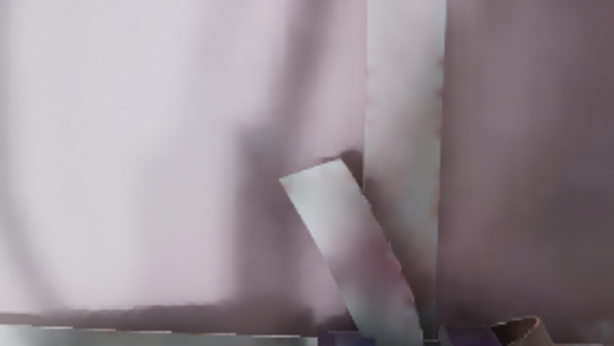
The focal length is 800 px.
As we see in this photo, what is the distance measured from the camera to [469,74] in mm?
99

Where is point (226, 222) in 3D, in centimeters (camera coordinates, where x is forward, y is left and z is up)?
(10.2, 1.0, -0.6)

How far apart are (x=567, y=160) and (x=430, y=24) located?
0.99 inches

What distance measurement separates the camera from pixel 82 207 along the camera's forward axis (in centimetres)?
10.2

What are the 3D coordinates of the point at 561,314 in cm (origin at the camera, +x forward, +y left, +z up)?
(10.4, -3.3, -1.8)

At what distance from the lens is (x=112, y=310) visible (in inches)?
4.10

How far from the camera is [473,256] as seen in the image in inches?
4.04

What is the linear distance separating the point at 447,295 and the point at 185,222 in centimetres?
3.5

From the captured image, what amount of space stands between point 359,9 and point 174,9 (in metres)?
0.02

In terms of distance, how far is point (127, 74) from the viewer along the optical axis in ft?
0.32

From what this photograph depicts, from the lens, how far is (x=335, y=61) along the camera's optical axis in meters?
0.10

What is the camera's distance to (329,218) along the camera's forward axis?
9.2 cm

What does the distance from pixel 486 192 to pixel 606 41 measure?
0.077ft

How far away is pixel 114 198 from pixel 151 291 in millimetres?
13

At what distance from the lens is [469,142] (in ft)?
0.33

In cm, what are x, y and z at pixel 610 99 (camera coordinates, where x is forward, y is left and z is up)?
(9.9, -3.8, 0.9)

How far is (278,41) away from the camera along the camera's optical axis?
98 mm
